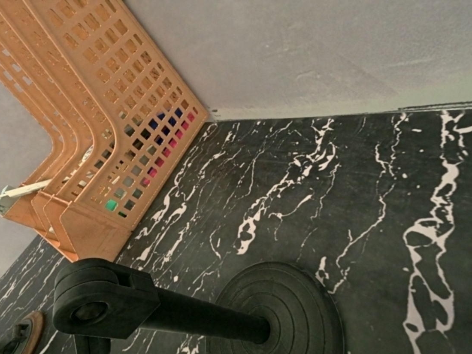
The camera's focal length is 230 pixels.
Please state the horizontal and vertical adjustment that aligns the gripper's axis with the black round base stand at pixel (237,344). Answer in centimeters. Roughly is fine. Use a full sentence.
The sideways and vertical offset from the gripper's axis to the black round base stand at pixel (237,344) is 3 centimetres left and 7 centimetres down.
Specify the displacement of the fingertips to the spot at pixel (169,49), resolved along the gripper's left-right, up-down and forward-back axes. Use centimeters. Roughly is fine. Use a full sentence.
Relative to the jaws and in their own frame, the spot at pixel (169,49) is 15 centimetres left, 22 centimetres up and 32 centimetres forward.
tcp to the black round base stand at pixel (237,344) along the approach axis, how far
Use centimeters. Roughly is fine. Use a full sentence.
The black round base stand at pixel (237,344) lies ahead of the gripper tips, along the gripper axis, by 7 centimetres.
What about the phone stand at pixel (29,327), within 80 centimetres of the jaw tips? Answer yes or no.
Yes.
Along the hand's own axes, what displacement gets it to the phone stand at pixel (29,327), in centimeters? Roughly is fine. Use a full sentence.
The fingertips will meet the phone stand at pixel (29,327) after a gripper-frame move of 35 centimetres left, 18 centimetres down and 21 centimetres forward.
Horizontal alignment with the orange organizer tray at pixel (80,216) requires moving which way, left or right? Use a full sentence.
Compared with the jaws, the orange organizer tray at pixel (80,216) is off to the left.
